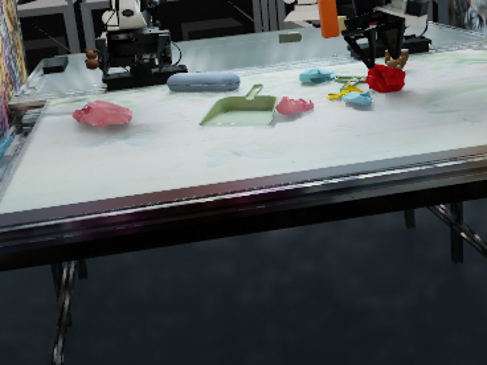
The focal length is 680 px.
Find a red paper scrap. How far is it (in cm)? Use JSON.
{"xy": [392, 82], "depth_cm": 128.2}
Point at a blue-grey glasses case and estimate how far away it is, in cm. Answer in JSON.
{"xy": [216, 82], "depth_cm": 143.9}
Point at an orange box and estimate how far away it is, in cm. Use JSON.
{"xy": [332, 29], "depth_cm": 200.2}
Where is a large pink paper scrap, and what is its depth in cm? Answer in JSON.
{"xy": [90, 113], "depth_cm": 124.9}
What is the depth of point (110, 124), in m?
1.27
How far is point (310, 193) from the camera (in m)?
0.92
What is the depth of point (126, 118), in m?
1.25
